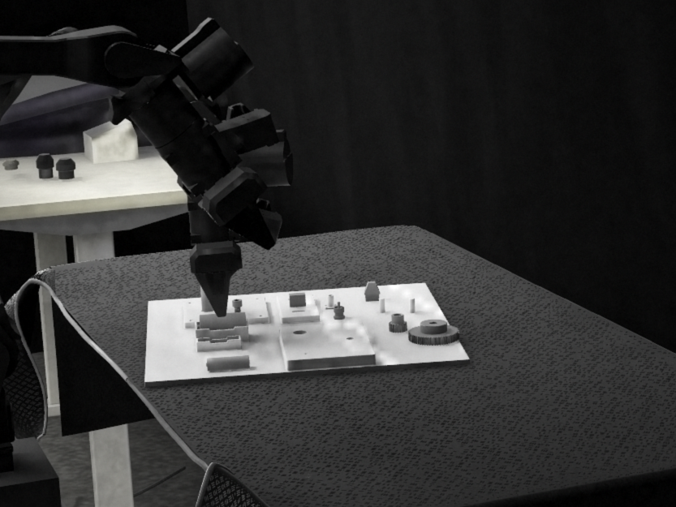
(1) Is the surface at 301,437 in excess of 3m from the lens?
Solution: Nope.
(2) Depth to the large grey round gear at pixel 426,337, please. [m] Tell me briefly.
Solution: Somewhere near 2.18m.
(3) camera to the thin grey cylinder at pixel 216,364 distance pls
[m] Tell me briefly.
Solution: 2.11m or so.
(4) How far away does the thick grey cylinder at pixel 234,320 sit from the point where this was shot in m? Tell me briefly.
Solution: The thick grey cylinder at pixel 234,320 sits about 2.23m away.
(5) how far away is the thin grey cylinder at pixel 216,364 from the surface at 658,450
[m] Tell me briefly.
Solution: They're about 0.57m apart.
(6) When you look at this photo, can you tell me which of the two, the white block at pixel 102,142 or the surface at 640,348, is positioned farther away from the camera that took it? Tell me briefly.
Solution: The white block at pixel 102,142 is deeper.
(7) How far does the camera sit from the surface at 475,379 in m? Tell me briefly.
Solution: Roughly 2.06m from the viewpoint.
